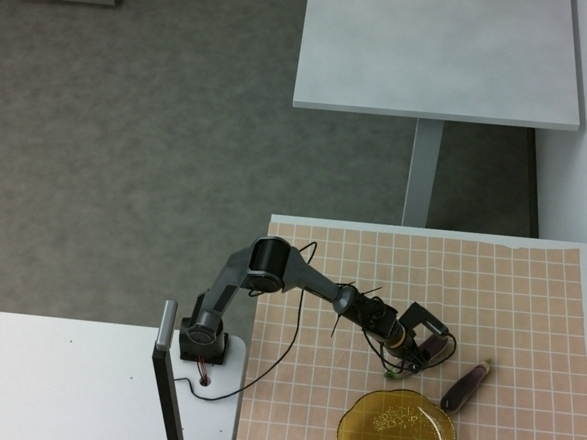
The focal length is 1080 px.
Comparing the spot at pixel (x=84, y=90) with the spot at pixel (x=54, y=380), the nearer to the camera is the spot at pixel (x=54, y=380).
The Euclidean distance from the spot at pixel (x=184, y=356) to the spot at pixel (x=54, y=380) measures 0.3 m.
Of the spot at pixel (x=416, y=170) and the spot at pixel (x=115, y=172), the lower depth value goes to the spot at pixel (x=416, y=170).
From the spot at pixel (x=84, y=90) to the spot at pixel (x=115, y=172) it is 0.4 m.
From the lens, the spot at pixel (x=461, y=357) is about 2.4 m away.
Measured in 3D, the distance from the spot at pixel (x=338, y=345) to the spot at pixel (x=461, y=357) is 0.3 m.
